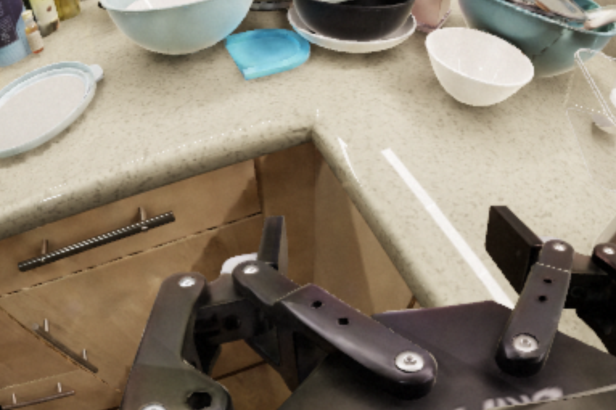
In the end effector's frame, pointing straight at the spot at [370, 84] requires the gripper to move up.
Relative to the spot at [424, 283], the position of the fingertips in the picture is higher.
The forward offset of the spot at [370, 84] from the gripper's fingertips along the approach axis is 12.0 inches.
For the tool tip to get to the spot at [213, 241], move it 6.7 inches left, 6.9 inches down and 12.2 inches forward.
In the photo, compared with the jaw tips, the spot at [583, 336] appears lower.
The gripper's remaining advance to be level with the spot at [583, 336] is 1.0 inches.
